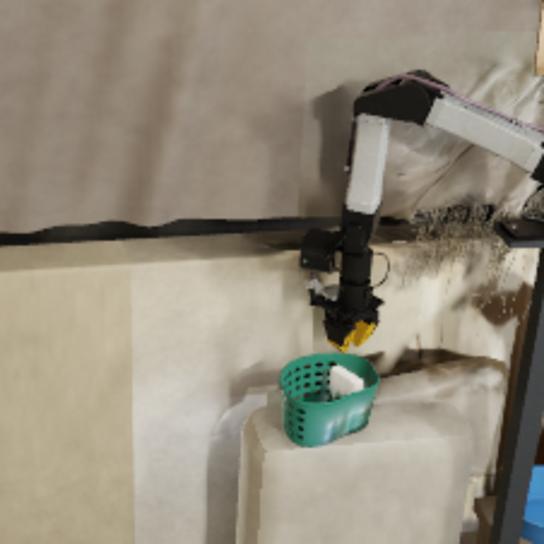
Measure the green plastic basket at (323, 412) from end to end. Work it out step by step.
Actual span ≈ 17.3 cm
Edges: (282, 400), (373, 400)
Apparent span = 373 - 282 = 91 px
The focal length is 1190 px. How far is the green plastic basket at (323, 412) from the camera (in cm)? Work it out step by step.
Depth = focal length × actual span / apparent span = 1190 × 17.3 / 91 = 226.2 cm
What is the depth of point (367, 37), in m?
2.058
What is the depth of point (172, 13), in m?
1.953
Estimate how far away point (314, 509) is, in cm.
226.6
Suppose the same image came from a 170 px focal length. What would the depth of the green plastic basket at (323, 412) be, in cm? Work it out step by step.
Depth = focal length × actual span / apparent span = 170 × 17.3 / 91 = 32.3 cm
